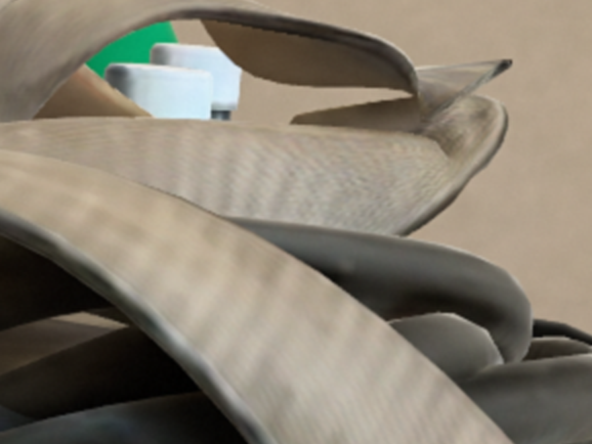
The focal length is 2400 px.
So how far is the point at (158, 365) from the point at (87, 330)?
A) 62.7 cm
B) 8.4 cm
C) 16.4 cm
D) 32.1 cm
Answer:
B) 8.4 cm
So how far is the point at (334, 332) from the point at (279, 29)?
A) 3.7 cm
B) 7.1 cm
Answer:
B) 7.1 cm
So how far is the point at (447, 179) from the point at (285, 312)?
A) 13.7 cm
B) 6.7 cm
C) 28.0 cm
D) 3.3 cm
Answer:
B) 6.7 cm
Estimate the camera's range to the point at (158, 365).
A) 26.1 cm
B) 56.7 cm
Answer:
A) 26.1 cm
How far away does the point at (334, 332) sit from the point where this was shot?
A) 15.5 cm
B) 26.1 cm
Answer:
B) 26.1 cm
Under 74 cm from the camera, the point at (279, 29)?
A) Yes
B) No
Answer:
A) Yes
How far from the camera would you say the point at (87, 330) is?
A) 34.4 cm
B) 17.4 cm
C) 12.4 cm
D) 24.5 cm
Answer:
A) 34.4 cm
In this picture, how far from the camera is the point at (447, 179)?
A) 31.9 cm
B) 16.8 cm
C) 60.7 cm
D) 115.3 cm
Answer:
A) 31.9 cm
